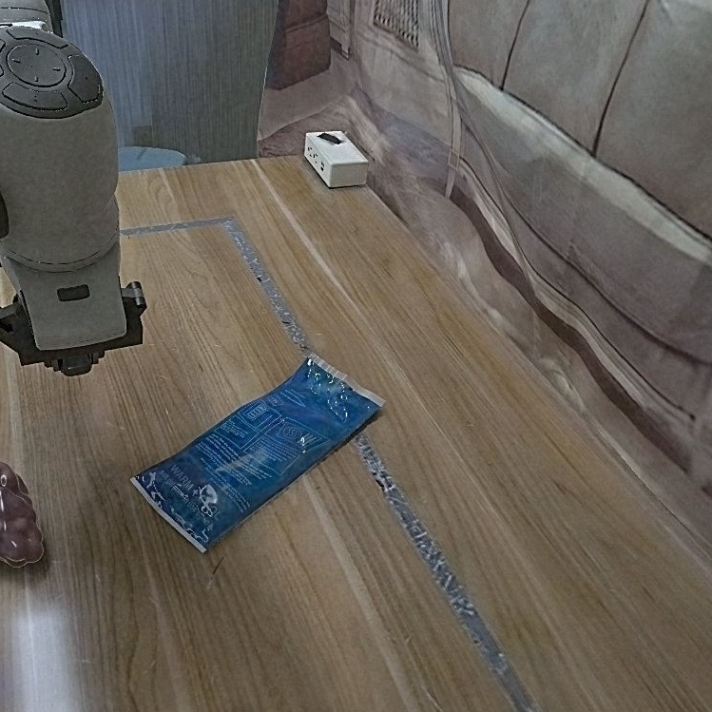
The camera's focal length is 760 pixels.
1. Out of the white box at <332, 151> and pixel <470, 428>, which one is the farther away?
The white box at <332, 151>
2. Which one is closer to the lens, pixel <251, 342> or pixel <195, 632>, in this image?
Pixel <195, 632>
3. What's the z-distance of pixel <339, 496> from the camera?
0.782 m
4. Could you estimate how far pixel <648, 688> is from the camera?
0.644 m
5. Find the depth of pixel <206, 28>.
2.404 m
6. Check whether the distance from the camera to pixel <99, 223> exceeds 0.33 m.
Yes
